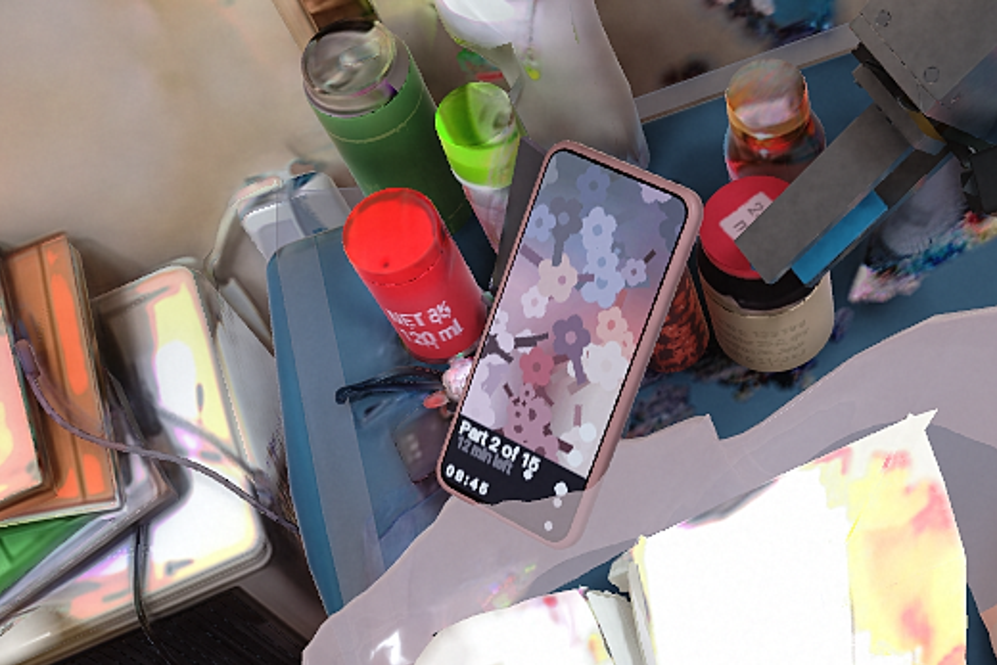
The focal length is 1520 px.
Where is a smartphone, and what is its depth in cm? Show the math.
Location: (551, 340)
Endpoints: (507, 500), (632, 164)
Size in the image = sqrt((632 - 507)^2 + (500 - 164)^2) = 358 px
Actual size: about 15.7 cm
Distance = focal length * actual size / size in the image = 1520 * 15.7 / 358 = 66.7 cm
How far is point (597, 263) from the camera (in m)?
0.653
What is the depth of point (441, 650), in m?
0.595
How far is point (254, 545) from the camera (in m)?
0.874
